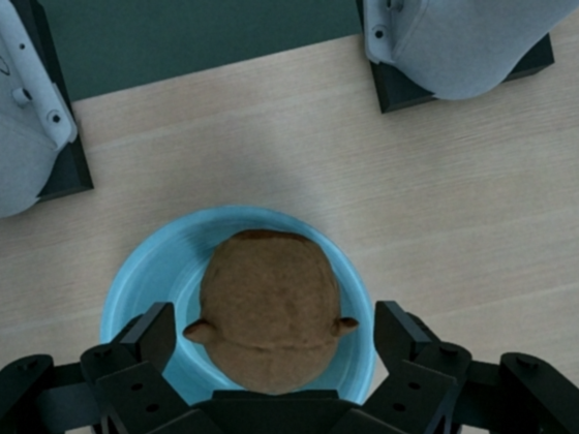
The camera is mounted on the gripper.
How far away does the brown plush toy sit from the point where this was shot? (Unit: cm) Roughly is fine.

19 cm

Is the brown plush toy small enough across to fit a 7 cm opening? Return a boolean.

false

